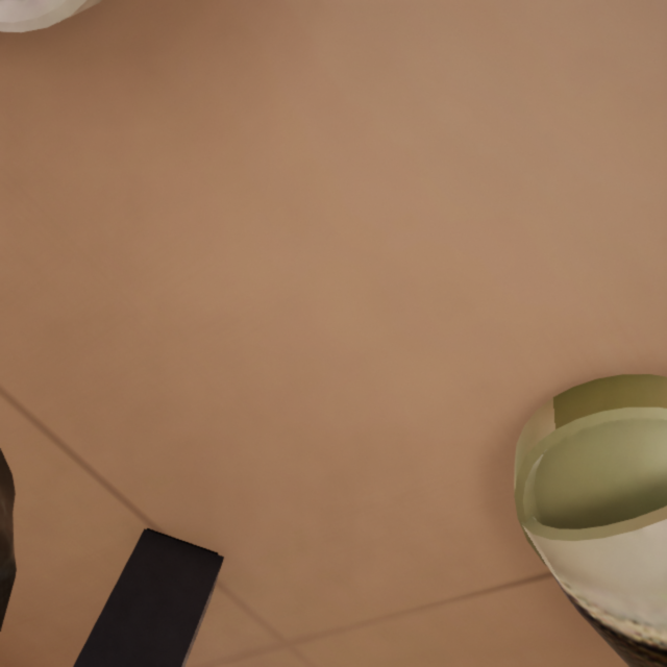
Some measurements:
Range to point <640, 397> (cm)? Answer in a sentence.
The estimated depth of point <640, 397> from the camera is 23.4cm.
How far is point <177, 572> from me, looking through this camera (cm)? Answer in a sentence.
Point <177, 572> lies at roughly 34.3cm from the camera.
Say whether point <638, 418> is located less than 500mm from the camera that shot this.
yep
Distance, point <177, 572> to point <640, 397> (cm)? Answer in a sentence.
Measured point to point, point <177, 572> and point <640, 397> are 22.6cm apart.
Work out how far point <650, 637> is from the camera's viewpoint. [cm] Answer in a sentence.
Point <650, 637> appears at a camera distance of 25.0cm.
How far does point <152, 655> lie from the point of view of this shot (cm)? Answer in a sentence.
The depth of point <152, 655> is 31.0cm.
